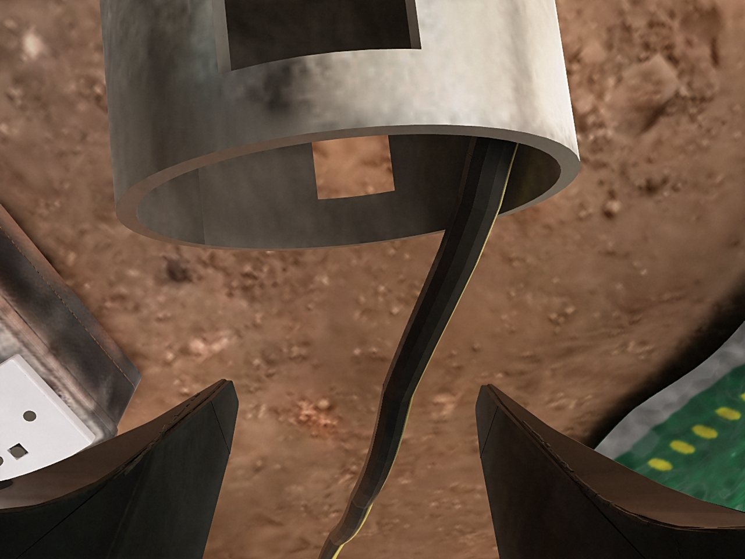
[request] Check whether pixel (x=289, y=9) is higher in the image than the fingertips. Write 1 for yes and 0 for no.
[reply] 1
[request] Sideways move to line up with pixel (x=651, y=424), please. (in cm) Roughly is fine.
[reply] 15cm right
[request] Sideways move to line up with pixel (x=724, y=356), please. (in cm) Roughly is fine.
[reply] 17cm right
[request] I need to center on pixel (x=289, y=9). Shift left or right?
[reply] left
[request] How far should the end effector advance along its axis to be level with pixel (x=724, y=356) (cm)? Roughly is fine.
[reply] around 9cm
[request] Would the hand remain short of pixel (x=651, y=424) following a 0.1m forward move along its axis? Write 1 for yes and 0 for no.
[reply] 0
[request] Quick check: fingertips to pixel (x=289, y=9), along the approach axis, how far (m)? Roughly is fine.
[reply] around 0.03m
